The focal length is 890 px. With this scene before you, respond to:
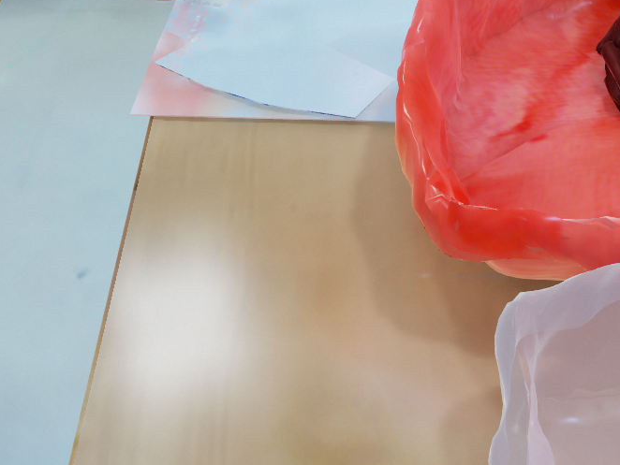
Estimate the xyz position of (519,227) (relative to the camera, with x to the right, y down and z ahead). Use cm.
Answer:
(6.5, -0.1, 27.4)

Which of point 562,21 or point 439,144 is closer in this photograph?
point 439,144

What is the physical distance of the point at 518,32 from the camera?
0.431 meters

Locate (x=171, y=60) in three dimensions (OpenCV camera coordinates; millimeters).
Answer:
(-67, -84, 442)

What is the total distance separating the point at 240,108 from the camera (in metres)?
0.412

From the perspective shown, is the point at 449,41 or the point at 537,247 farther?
the point at 449,41

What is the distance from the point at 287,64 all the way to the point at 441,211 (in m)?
0.171

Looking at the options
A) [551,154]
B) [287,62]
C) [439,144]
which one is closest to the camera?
[439,144]

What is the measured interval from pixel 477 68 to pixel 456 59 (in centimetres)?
3.2

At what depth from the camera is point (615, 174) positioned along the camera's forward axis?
0.360 m

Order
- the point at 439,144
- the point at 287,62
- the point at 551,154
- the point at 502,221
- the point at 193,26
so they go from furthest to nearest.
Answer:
the point at 193,26 → the point at 287,62 → the point at 551,154 → the point at 439,144 → the point at 502,221

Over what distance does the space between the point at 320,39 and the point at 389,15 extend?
0.040m

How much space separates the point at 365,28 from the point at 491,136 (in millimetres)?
104

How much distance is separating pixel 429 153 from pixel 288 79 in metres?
0.130

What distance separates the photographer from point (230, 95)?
41.9cm

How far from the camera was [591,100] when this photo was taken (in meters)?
0.393

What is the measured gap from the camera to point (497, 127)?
0.386 m

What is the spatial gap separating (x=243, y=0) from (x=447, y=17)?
14.8 centimetres

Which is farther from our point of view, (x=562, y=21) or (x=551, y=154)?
(x=562, y=21)

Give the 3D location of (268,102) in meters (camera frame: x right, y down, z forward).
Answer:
(-0.019, -0.059, 0.408)

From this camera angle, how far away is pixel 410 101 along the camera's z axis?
1.045 ft

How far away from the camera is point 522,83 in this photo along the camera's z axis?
1.328 feet

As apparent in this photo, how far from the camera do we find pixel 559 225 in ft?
0.877
